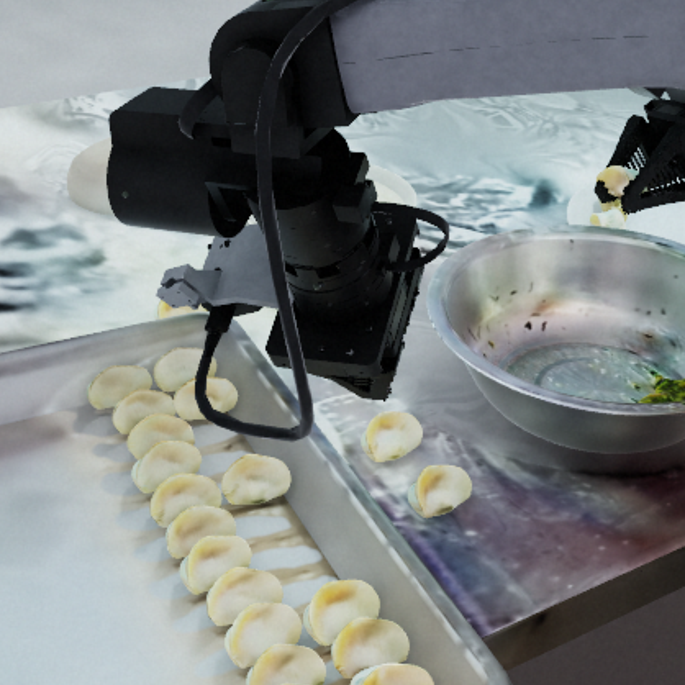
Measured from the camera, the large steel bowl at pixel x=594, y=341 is 112 cm away.
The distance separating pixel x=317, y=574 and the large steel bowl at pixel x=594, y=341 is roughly 38 cm.
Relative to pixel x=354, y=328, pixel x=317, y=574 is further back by 18 cm.
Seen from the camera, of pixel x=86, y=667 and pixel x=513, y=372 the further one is pixel x=513, y=372.
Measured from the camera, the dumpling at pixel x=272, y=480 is 93 cm away.
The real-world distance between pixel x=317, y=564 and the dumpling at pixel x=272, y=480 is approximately 8 cm.
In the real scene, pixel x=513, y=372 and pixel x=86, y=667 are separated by 45 cm, point to point.
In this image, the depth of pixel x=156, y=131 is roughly 63 cm.
